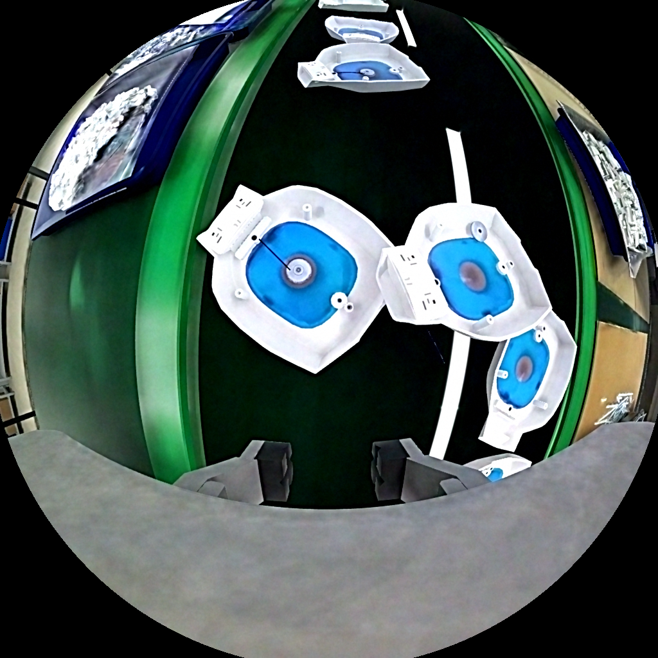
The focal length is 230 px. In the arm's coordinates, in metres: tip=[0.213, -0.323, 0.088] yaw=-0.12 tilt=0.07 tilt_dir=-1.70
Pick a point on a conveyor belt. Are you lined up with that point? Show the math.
Conveyor belt: at (196, 431)
Where the gripper would land: (331, 400)
Offset right in the picture ≈ -0.106 m
Offset up in the picture ≈ -0.033 m
Picture right, in the arm's axes = (cos(yaw), sin(yaw)) = (cos(-0.12), sin(-0.12)) = (0.993, -0.120)
Picture up, in the arm's axes = (-sin(yaw), cos(yaw)) = (0.120, 0.993)
Move = offset right × picture right + offset up × picture up = -0.106 × (0.993, -0.120) + (-0.033) × (0.120, 0.993) = (-0.109, -0.020) m
Target = tip + move = (0.213, -0.323) + (-0.109, -0.020) = (0.104, -0.343) m
Distance to move = √((-0.109)² + (-0.020)²) = 0.111 m
Lined up (within 0.02 m)? 0.111 ≥ 0.02, so no
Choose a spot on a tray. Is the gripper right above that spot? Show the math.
Tray: at (172, 118)
Where the gripper would land: (331, 400)
Offset right in the picture ≈ -0.123 m
Offset up in the picture ≈ 0.219 m
Picture right, in the arm's axes = (cos(yaw), sin(yaw)) = (cos(-0.12), sin(-0.12)) = (0.993, -0.120)
Picture up, in the arm's axes = (-sin(yaw), cos(yaw)) = (0.120, 0.993)
Move = offset right × picture right + offset up × picture up = -0.123 × (0.993, -0.120) + 0.219 × (0.120, 0.993) = (-0.096, 0.232) m
Target = tip + move = (0.213, -0.323) + (-0.096, 0.232) = (0.117, -0.091) m
Distance to move = √((-0.096)² + 0.232²) = 0.251 m
Lined up (within 0.02 m)? 0.251 ≥ 0.02, so no
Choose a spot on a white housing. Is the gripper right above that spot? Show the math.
White housing: at (349, 65)
Where the gripper would land: (331, 400)
Offset right in the picture ≈ 0.023 m
Offset up in the picture ≈ 0.316 m
Picture right, in the arm's axes = (cos(yaw), sin(yaw)) = (cos(-0.12), sin(-0.12)) = (0.993, -0.120)
Picture up, in the arm's axes = (-sin(yaw), cos(yaw)) = (0.120, 0.993)
Move = offset right × picture right + offset up × picture up = 0.023 × (0.993, -0.120) + 0.316 × (0.120, 0.993) = (0.061, 0.311) m
Target = tip + move = (0.213, -0.323) + (0.061, 0.311) = (0.274, -0.012) m
Distance to move = √(0.061² + 0.311²) = 0.317 m
Lined up (within 0.02 m)? 0.317 ≥ 0.02, so no
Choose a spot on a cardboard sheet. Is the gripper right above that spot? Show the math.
Cardboard sheet: at (587, 385)
Where the gripper would land: (331, 400)
Offset right in the picture ≈ 0.289 m
Offset up in the picture ≈ -0.019 m (as if seen from straight overhead; perspective puts the point's pixel above the landing spot)
Picture right, in the arm's axes = (cos(yaw), sin(yaw)) = (cos(-0.12), sin(-0.12)) = (0.993, -0.120)
Picture up, in the arm's axes = (-sin(yaw), cos(yaw)) = (0.120, 0.993)
Move = offset right × picture right + offset up × picture up = 0.289 × (0.993, -0.120) + (-0.019) × (0.120, 0.993) = (0.285, -0.054) m
Target = tip + move = (0.213, -0.323) + (0.285, -0.054) = (0.498, -0.377) m
Distance to move = √(0.285² + (-0.054)²) = 0.290 m
Lined up (within 0.02 m)? 0.290 ≥ 0.02, so no
